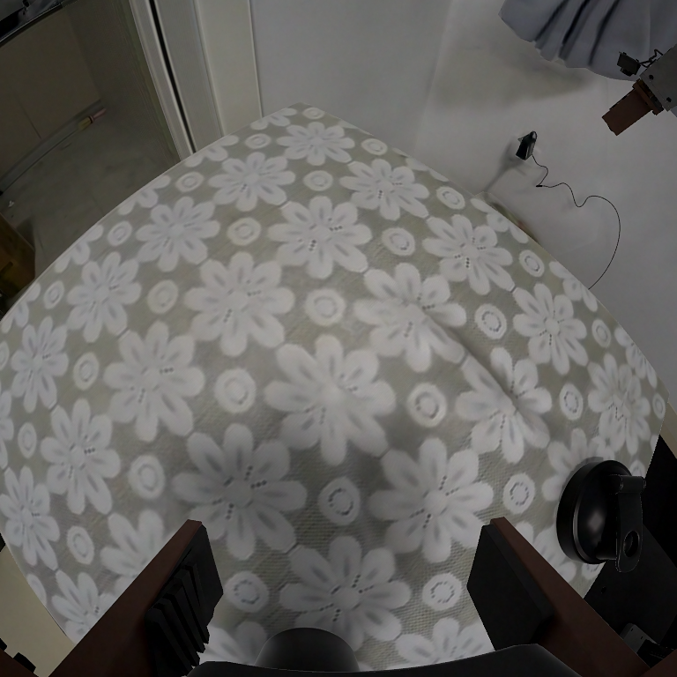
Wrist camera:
Q1. Distance between the spot at pixel <581, 531> and the black lid seen at <598, 533> please
[A] 15.6 centimetres
[B] 7.3 centimetres
[C] 1.6 centimetres
[D] 3.4 centimetres
A1. C

Q2. Depth of the spot at pixel <199, 561> from the viewer?
[A] 2.7 centimetres
[B] 6.4 centimetres
[C] 4.2 centimetres
[D] 9.8 centimetres
A2. B

Q3. the camera and the black lid seen at <598, 533> less than 30 centimetres apart?
[A] No
[B] Yes
A3. B

Q4. Does the gap between the lens and the spot at pixel <603, 480> exceed 9 centimetres?
[A] No
[B] Yes
A4. B

